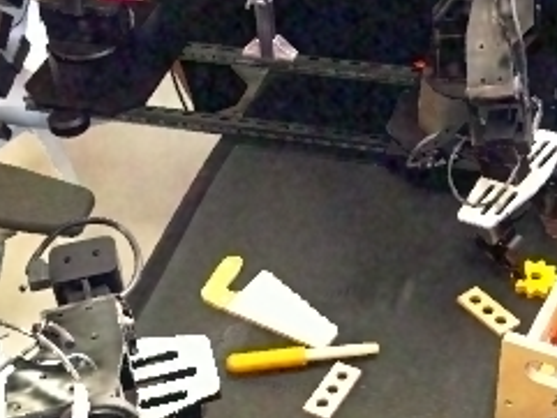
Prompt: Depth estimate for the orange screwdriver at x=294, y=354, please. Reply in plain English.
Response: About 115.7 cm.

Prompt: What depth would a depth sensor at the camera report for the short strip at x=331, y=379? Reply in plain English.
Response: Maybe 114.3 cm.

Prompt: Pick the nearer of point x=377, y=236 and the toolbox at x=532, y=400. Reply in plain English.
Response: The toolbox at x=532, y=400, by the look of it.

